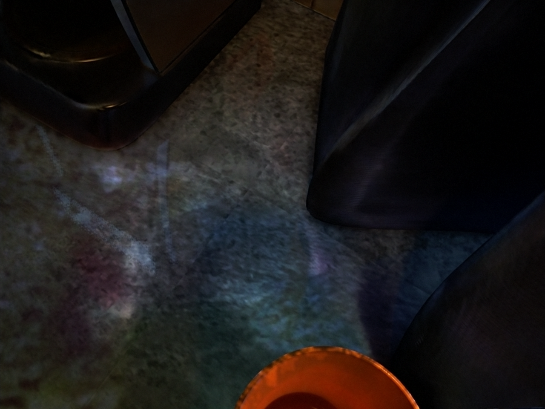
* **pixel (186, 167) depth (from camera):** 34.9 centimetres.
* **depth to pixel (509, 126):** 26.8 centimetres.
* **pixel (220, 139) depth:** 36.5 centimetres.
